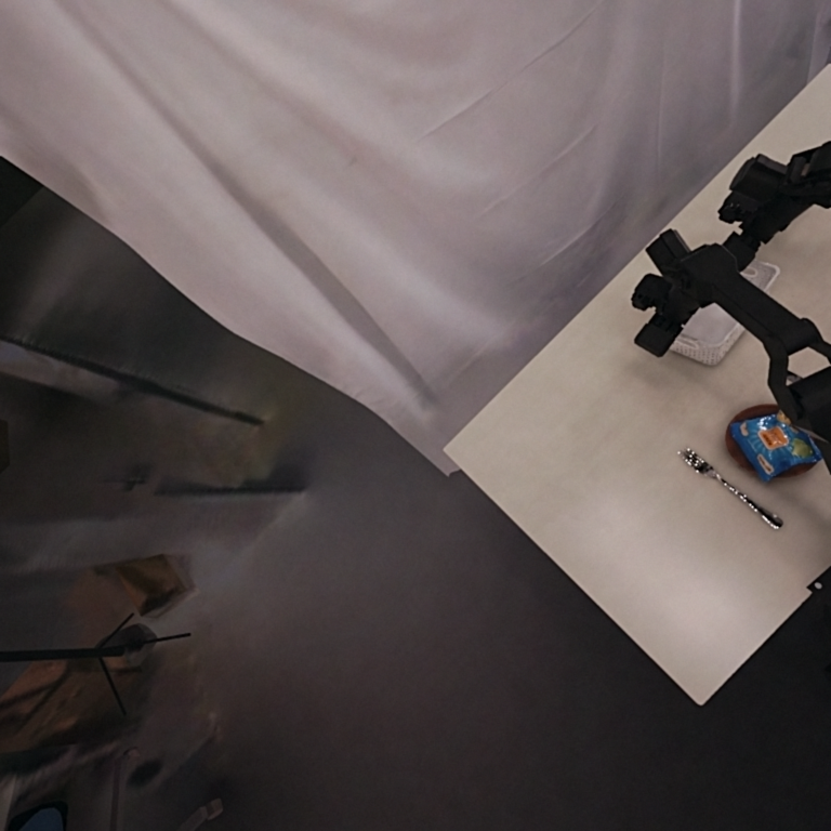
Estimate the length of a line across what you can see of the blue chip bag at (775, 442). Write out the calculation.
Real size ≈ 10.3 cm
Edge pixels: (766, 416), (785, 469)
Size in pixels = √((785 − 766)² + (469 − 416)²) = 56 px
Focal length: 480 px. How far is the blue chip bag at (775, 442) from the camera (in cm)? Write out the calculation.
Distance = focal length × real size / size in pixels = 480 × 10.3 / 56 = 88.3 cm
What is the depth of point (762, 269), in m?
0.981
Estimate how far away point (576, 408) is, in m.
1.102
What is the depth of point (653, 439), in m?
0.999
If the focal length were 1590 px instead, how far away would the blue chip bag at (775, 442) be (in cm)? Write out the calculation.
Distance = focal length × real size / size in pixels = 1590 × 10.3 / 56 = 292.4 cm
